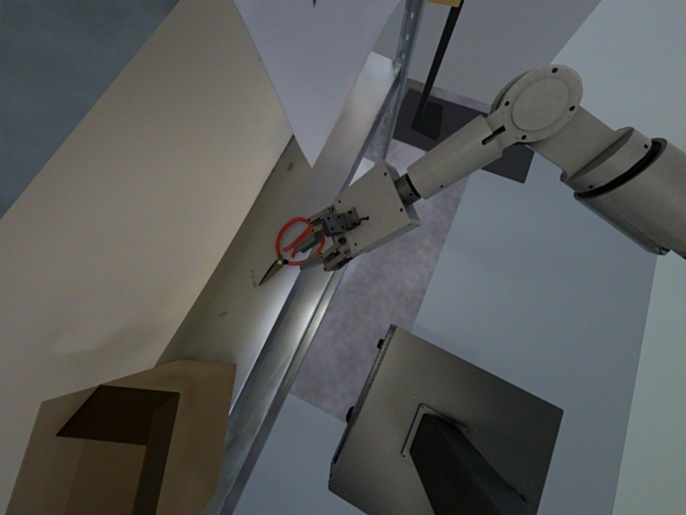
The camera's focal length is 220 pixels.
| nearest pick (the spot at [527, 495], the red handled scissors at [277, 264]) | the red handled scissors at [277, 264] |
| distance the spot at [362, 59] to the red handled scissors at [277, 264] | 33 cm |
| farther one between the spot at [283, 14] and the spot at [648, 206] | the spot at [648, 206] |
